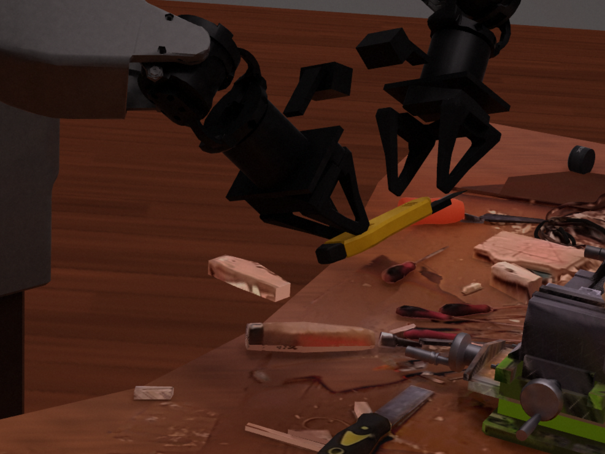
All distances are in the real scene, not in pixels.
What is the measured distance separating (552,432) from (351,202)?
0.858ft

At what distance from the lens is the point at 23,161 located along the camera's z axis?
5.410 ft

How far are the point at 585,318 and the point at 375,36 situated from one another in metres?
0.315

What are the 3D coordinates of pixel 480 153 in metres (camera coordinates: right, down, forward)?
(0.161, -0.067, 1.394)

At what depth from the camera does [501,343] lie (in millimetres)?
1405

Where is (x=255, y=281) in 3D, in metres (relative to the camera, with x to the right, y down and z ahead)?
(-0.048, 0.056, 1.583)

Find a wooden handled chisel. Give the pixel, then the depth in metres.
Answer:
[340, 335], 1.453 metres

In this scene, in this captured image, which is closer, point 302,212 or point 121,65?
point 121,65

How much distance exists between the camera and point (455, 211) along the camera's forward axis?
1815 mm

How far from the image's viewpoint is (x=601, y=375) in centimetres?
128.6

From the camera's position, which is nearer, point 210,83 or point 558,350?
point 210,83

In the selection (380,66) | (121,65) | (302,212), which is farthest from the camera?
(380,66)

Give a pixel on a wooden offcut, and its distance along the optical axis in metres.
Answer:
[254, 279], 1.585 metres

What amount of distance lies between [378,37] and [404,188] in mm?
145

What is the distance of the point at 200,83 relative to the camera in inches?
46.63

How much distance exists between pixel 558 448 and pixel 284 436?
0.231 meters

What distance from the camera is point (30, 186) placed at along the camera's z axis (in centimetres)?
166.6

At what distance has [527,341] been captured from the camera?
4.293ft

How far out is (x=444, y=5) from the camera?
146.8cm
